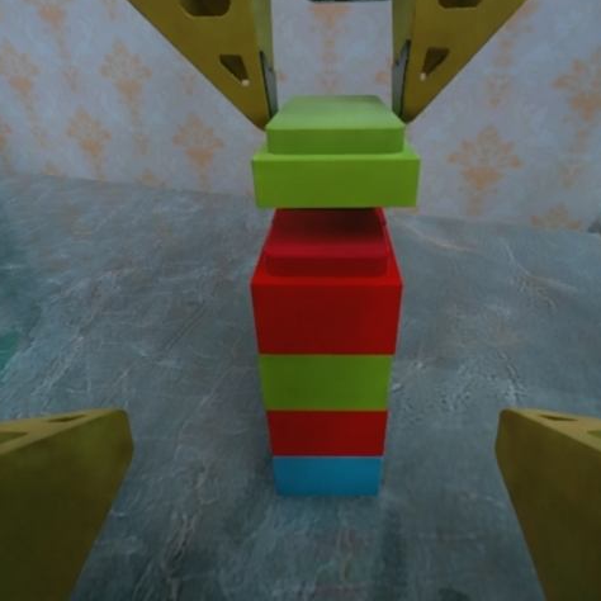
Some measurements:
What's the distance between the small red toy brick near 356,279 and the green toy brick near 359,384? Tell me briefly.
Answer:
Best guess: 29mm.
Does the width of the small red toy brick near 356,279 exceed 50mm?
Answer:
No.
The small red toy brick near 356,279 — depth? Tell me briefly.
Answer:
Looks like 83mm.
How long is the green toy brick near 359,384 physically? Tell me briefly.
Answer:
My estimate is 31mm.
